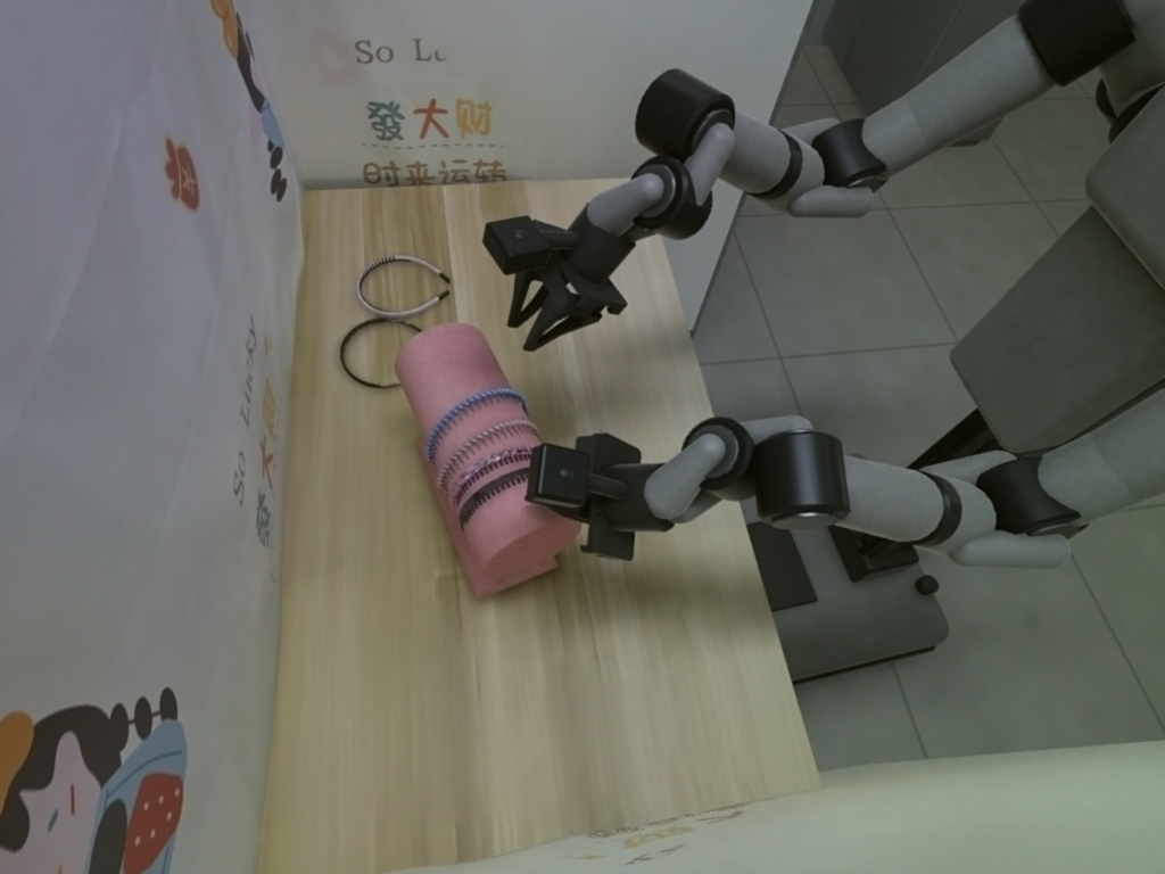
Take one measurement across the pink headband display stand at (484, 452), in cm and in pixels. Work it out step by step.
Physical size ~ 32.7 cm
Endpoints: (434, 326), (534, 576)
Size in pixels = sqrt((534 - 434)**2 + (576 - 326)**2) = 269 px
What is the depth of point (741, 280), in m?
2.091
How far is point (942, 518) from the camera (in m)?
0.528
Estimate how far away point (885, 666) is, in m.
1.528
